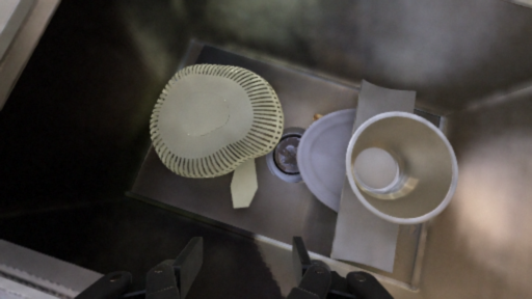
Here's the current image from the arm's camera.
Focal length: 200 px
Query: Find how much the pale yellow colander is above or below the end effector axis, per the wrist camera. Tell me briefly.
Result: Estimate: 10.3 centimeters up.
Query: Report the horizontal and vertical correction that brings the gripper in line with the cream bowl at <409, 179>. Tell me briefly.
Result: Move 24.7 centimeters to the right and 2.2 centimeters up.
Query: how far in front of the tool tip is the pale yellow colander, along the approach
Tell me briefly.
Result: Approximately 11.1 centimeters.
Query: Which way to the pale yellow colander from the tool tip, left or right? Tell me briefly.
Result: That's left.
Query: Before grasping the spot at <300, 80>, what lateral and vertical alignment move is needed? Use a full sentence.
Result: Move 8.6 centimeters to the right and 21.0 centimeters up to align with the spot at <300, 80>.
Query: What's the approach distance from the fingertips to the cream bowl? Tell me briefly.
Result: Approx. 16.4 centimeters.
Query: What's the image-vertical offset of the spot at <292, 130> from the gripper's line in the wrist camera? Tell me briefly.
Result: Go 10.6 centimeters up.
Query: what sideways move puts the gripper in line with the spot at <364, 251>? Tell me briefly.
Result: About 17.3 centimeters to the right, I think.
